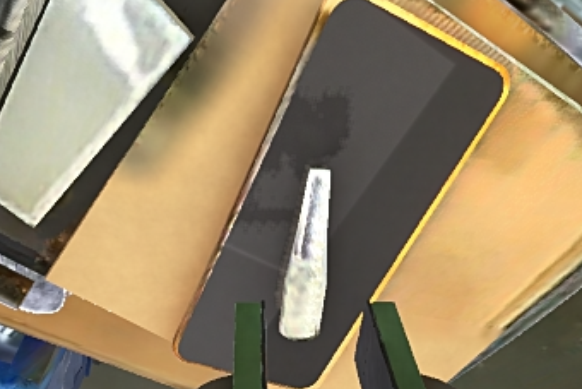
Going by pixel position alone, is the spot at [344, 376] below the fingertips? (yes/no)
Yes
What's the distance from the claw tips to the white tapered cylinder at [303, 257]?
5.5 centimeters
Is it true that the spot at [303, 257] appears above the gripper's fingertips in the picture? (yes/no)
Yes
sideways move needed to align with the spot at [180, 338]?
5.4 centimeters to the left
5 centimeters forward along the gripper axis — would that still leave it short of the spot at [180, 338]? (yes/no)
Yes
